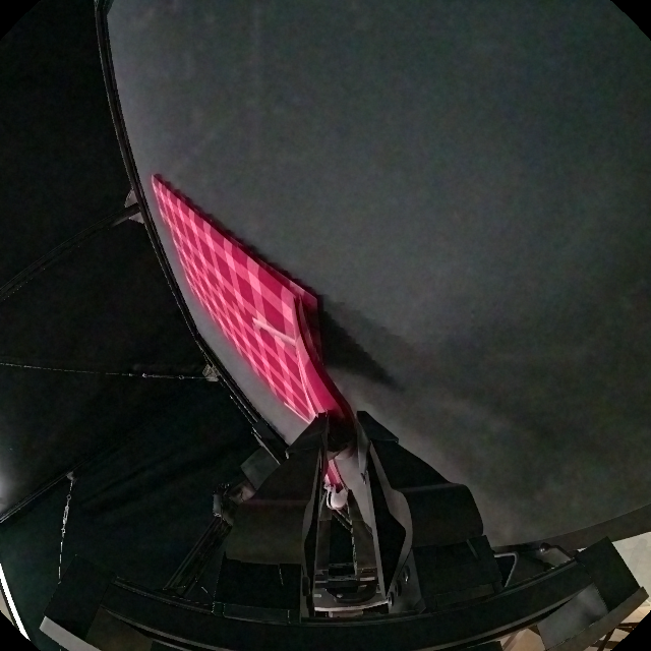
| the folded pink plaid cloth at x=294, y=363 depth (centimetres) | 23.5 |
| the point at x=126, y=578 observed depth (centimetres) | 48.6 |
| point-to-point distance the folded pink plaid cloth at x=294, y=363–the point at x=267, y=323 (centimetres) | 3.8 |
